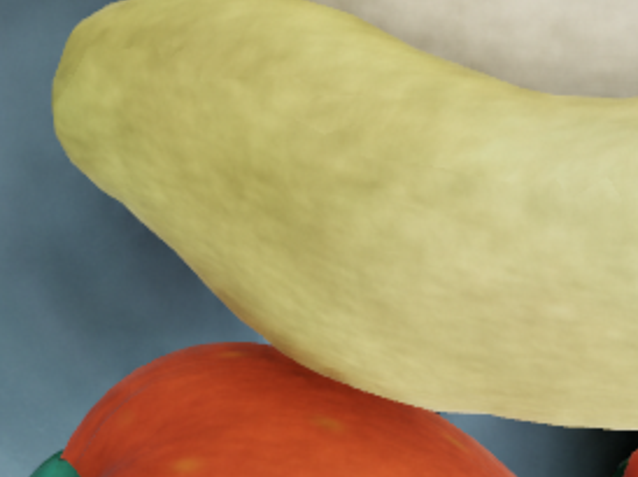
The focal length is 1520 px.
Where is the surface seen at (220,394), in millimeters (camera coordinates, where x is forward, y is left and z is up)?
(117, 8, -12)

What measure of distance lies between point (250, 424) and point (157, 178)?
0.066 ft

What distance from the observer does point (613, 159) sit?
0.289 feet

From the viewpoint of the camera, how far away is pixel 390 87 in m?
0.095

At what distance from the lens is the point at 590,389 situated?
100mm

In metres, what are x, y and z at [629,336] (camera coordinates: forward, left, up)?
(0.094, -0.019, -0.006)

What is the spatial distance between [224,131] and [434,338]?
0.020 metres

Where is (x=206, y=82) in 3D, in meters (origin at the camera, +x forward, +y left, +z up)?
(0.101, 0.008, 0.010)

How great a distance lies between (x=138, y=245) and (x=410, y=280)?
6.8 cm

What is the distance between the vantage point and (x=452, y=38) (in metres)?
0.099

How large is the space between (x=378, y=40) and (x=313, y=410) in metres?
0.032

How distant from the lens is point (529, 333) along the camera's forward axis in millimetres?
97

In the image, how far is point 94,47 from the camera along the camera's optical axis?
10.7 cm

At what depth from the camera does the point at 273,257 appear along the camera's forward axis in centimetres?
10.5

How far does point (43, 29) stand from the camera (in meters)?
0.145

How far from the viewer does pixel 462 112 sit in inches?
3.66
